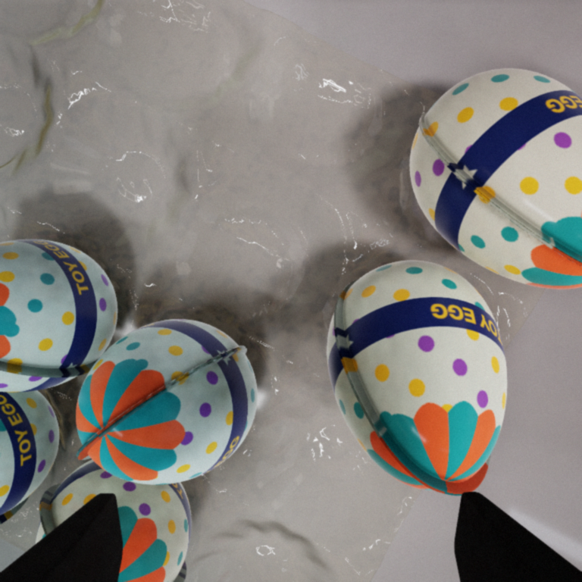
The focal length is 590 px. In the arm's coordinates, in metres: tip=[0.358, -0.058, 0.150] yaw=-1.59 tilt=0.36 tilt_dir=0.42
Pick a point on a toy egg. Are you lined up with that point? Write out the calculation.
Toy egg: at (428, 360)
Where the gripper would land: (328, 393)
Gap right in the picture ≈ 0.028 m
Gap up in the picture ≈ 0.023 m
Picture right, in the arm's axes = (cos(yaw), sin(yaw)) = (cos(-1.59), sin(-1.59)) = (-0.019, -1.000)
Picture up, in the arm's axes = (-sin(yaw), cos(yaw)) = (1.000, -0.019)
Move = gap right × picture right + gap up × picture up = 0.028 × (-0.019, -1.000) + 0.023 × (1.000, -0.019) = (0.022, -0.028) m
Target = tip + move = (0.358, -0.058) + (0.022, -0.028) = (0.380, -0.086) m
Length of the move = √(0.022² + (-0.028)²) = 0.036 m
Lined up (within 0.02 m)? 0.036 ≥ 0.02, so no
